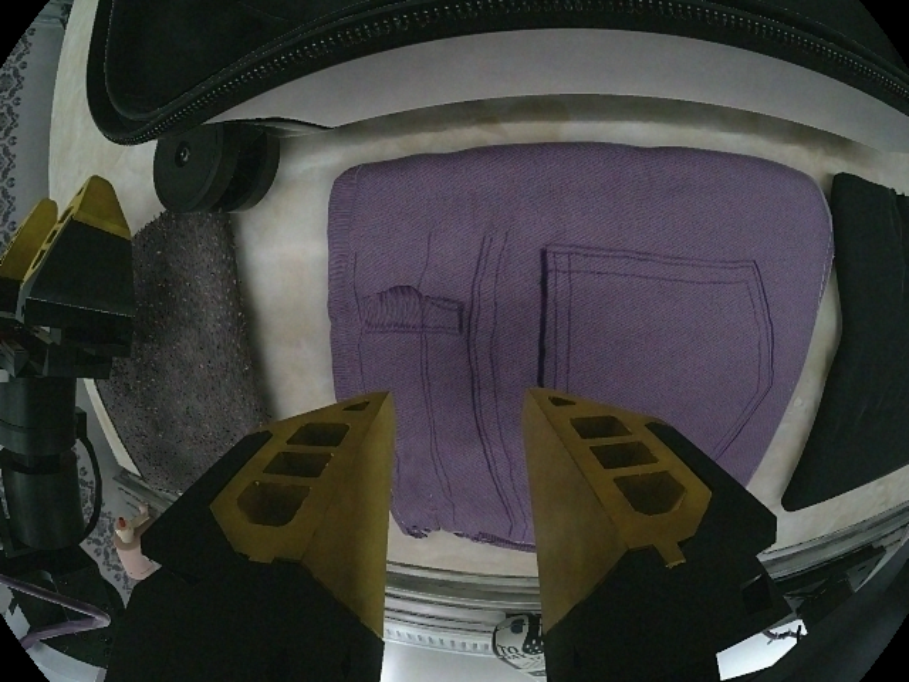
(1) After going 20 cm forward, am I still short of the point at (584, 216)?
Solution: Nope
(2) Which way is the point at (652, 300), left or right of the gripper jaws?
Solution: right
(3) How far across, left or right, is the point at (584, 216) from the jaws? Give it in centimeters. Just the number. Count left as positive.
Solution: -5.1
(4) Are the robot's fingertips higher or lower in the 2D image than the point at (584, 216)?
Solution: Lower
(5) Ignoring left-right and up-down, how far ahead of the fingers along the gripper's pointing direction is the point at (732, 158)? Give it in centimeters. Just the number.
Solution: 6.4
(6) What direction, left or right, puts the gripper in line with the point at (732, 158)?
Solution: right
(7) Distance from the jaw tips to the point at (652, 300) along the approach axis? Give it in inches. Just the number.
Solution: 2.1
